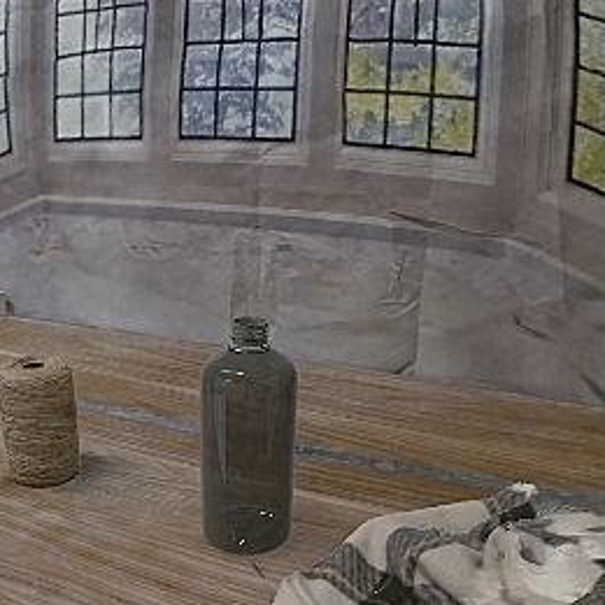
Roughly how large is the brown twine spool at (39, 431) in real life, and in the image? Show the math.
Actual span ≈ 11.7 cm
Endpoints: (32, 356), (45, 488)
Span in pixels = √((45 - 32)² + (488 - 356)²) = 133 px
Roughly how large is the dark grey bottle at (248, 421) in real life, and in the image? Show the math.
Actual span ≈ 17.0 cm
Endpoints: (248, 316), (248, 556)
Span in pixels = 556 - 316 = 240 px
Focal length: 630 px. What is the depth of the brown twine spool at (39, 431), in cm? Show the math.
Distance from the camera = focal length · actual span / span in pixels = 630 · 11.7 / 133 = 55.4 cm
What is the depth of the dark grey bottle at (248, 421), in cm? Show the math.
Distance from the camera = focal length · actual span / span in pixels = 630 · 17.0 / 240 = 44.6 cm
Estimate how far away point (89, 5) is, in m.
0.852
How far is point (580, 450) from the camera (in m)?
0.589
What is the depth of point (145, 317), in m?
0.977
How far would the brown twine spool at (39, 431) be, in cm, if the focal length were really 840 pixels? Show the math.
Distance from the camera = focal length · actual span / span in pixels = 840 · 11.7 / 133 = 73.9 cm
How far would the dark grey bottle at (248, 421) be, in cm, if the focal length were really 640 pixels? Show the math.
Distance from the camera = focal length · actual span / span in pixels = 640 · 17.0 / 240 = 45.3 cm
